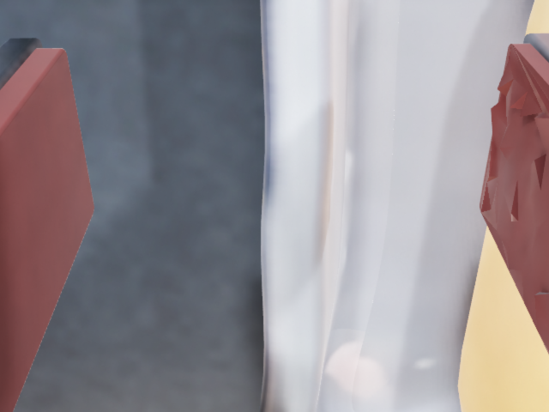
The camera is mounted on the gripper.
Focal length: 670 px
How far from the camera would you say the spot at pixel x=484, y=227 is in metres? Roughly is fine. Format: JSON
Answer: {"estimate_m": 0.16}
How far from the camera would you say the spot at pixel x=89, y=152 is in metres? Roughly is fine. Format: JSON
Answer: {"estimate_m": 0.16}
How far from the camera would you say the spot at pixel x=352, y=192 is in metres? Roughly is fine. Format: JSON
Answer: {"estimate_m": 0.16}
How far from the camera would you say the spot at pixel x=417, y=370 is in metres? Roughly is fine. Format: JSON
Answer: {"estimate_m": 0.18}
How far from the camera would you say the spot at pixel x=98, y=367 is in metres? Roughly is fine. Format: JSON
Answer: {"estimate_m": 0.19}
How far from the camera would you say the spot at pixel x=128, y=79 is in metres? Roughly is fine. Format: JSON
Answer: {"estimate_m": 0.15}
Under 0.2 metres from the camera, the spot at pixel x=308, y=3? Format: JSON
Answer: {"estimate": true}
